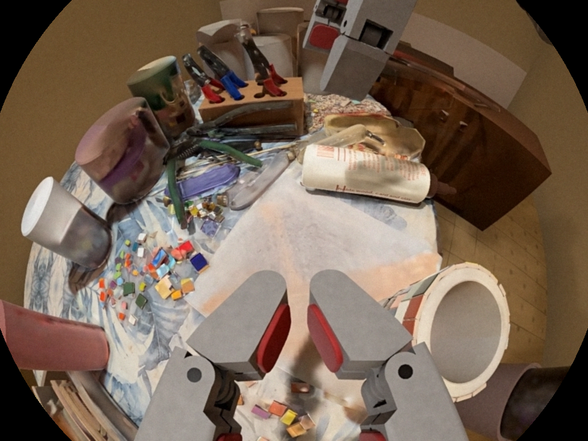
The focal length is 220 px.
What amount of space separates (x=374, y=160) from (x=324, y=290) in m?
0.234

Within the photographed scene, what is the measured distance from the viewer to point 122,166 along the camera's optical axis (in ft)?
0.866

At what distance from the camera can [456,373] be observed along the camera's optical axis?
0.349 ft

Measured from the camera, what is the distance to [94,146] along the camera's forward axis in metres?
0.231

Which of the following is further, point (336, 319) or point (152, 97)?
point (152, 97)

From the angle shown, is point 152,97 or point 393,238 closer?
point 393,238

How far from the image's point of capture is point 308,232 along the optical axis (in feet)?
0.967

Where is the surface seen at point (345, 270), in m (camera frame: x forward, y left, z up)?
(0.269, -0.067, -0.064)

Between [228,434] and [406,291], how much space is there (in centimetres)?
15.9

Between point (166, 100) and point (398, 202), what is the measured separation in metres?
0.471

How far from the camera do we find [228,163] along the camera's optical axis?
34.4 cm

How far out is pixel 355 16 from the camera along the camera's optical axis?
0.087 m

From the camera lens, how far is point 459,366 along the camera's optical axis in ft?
0.376

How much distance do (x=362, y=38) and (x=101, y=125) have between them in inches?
17.15

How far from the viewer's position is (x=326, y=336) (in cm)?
7.5

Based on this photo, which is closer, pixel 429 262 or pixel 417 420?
pixel 417 420

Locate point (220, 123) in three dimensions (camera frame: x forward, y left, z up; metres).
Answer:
(0.328, 0.126, 0.165)
